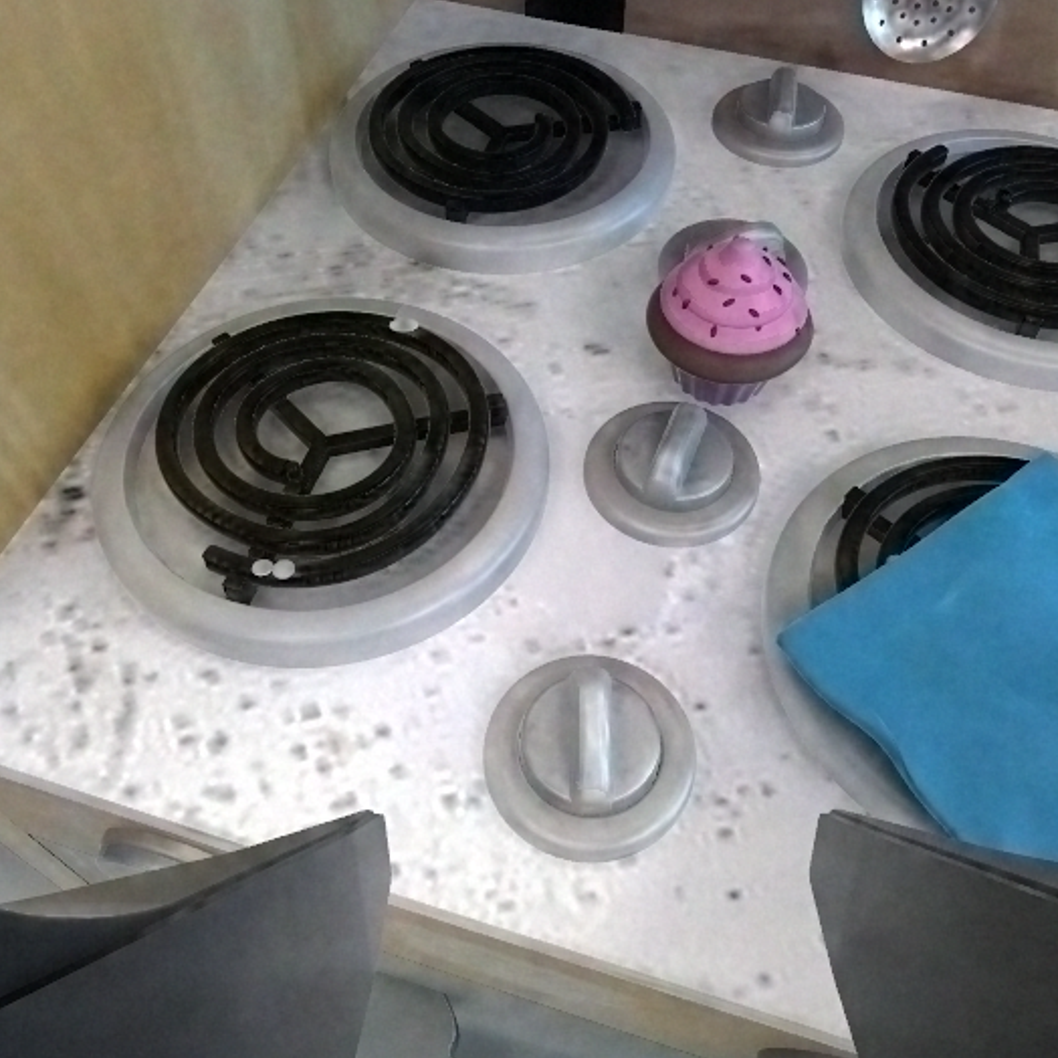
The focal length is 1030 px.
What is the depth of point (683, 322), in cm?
31.1
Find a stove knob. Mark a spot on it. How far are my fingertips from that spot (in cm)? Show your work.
Where the fingertips would meet: at (600, 840), depth ≈ 12.7 cm
Stove knob: at (614, 744), depth ≈ 25.6 cm
Forward = object depth - fingertip depth = 25.6 - 12.7 = 12.9 cm
Right of the fingertips ≈ 0.8 cm
Down from the fingertips ≈ 1.9 cm
Straight-line distance = sqrt(forward^2 + right^2 + down^2) = sqrt(12.9^2 + 0.8^2 + 1.9^2) = 13.1 cm
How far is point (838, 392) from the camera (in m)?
0.343
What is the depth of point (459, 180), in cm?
37.9
